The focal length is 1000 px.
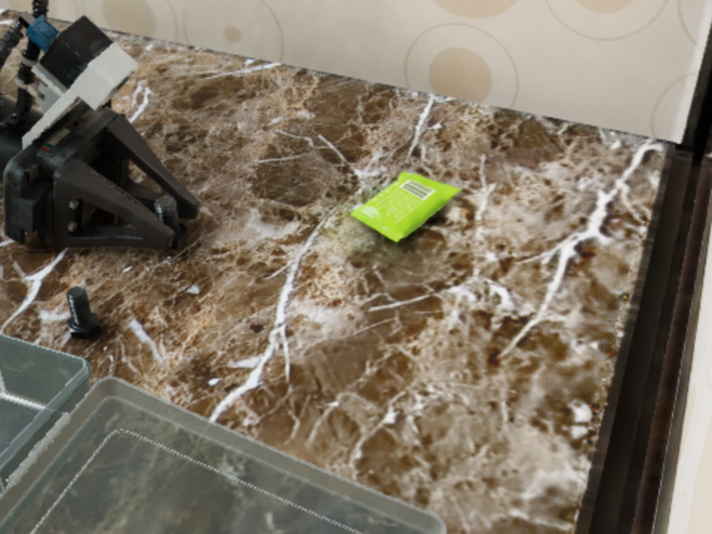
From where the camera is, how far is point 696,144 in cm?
81.7

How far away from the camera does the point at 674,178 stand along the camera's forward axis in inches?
30.50

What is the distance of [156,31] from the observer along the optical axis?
0.981 m

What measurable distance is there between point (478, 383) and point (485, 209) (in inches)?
6.73

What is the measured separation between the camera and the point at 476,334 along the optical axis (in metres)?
0.614

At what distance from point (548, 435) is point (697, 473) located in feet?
0.324

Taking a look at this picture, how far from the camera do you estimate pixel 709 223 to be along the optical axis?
29.58 inches

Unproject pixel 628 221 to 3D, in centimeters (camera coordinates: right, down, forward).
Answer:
(19.4, -3.2, 70.2)

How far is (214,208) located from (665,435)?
1.125 ft

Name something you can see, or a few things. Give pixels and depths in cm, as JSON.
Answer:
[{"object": "black screw", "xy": [83, 316], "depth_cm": 60.3}, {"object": "green packet", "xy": [413, 208], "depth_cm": 69.5}]

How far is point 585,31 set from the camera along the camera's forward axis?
0.821m

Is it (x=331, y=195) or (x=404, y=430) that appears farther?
(x=331, y=195)

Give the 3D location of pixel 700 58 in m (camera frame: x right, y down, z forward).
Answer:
(0.280, -0.170, 0.799)

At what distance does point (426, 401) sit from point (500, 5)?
405 mm

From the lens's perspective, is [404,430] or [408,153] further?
[408,153]

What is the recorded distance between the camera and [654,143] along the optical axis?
2.560ft

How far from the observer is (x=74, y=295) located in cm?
59.4

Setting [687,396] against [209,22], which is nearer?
[687,396]
